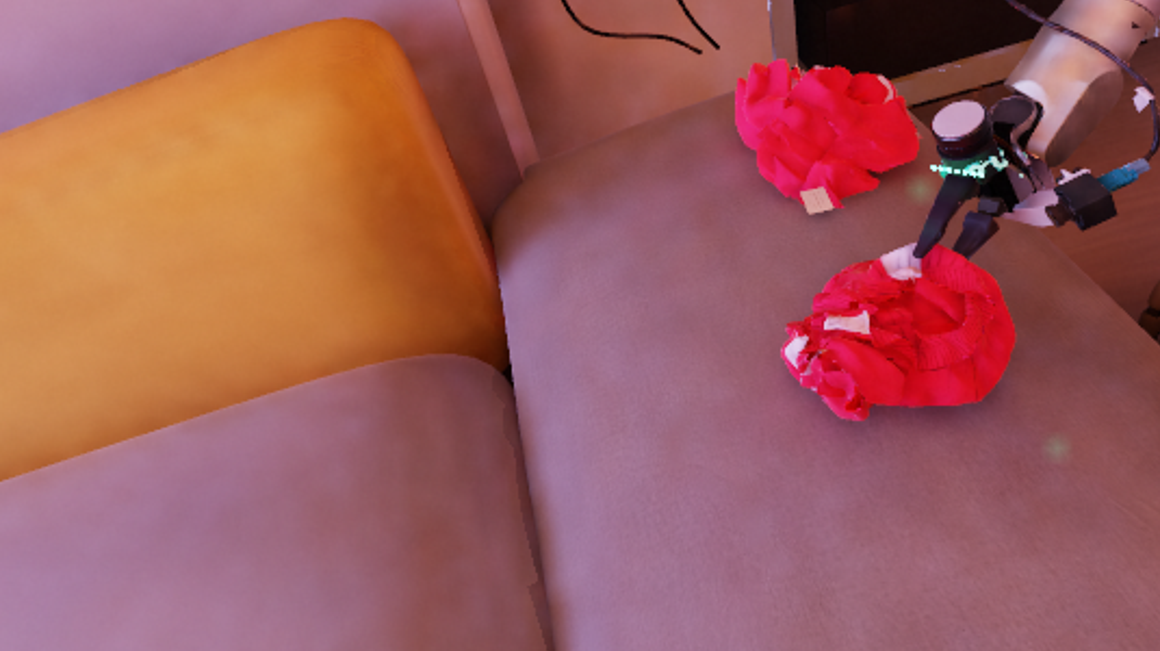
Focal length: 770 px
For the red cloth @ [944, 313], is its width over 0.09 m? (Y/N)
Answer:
Y
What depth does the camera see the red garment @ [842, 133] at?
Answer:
The distance between the lens and the red garment @ [842, 133] is 0.871 m.
